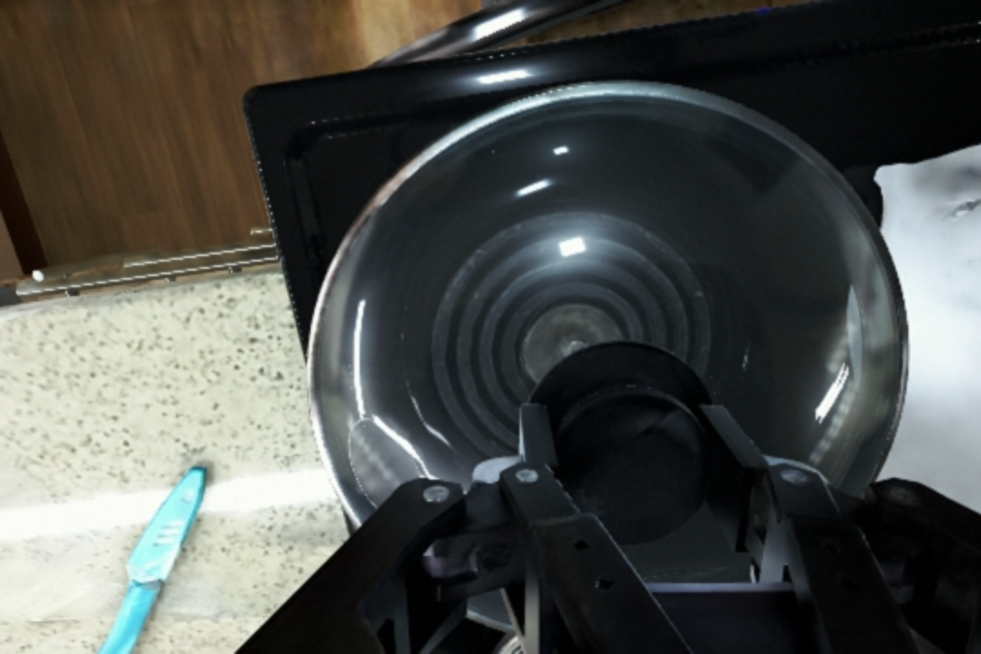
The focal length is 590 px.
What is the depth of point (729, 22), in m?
0.28
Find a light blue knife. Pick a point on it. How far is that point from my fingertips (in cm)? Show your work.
Where the fingertips would meet: at (618, 436), depth ~ 17.0 cm
Light blue knife: at (135, 605), depth ~ 40.7 cm
Ahead = object depth - fingertip depth = 40.7 - 17.0 = 23.7 cm
Right of the fingertips ~ -29.2 cm
Down from the fingertips ~ 16.0 cm
Distance = sqrt(ahead**2 + right**2 + down**2) = sqrt(23.7**2 + (-29.2)**2 + 16.0**2) = 40.9 cm
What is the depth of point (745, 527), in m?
0.13
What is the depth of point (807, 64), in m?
0.29
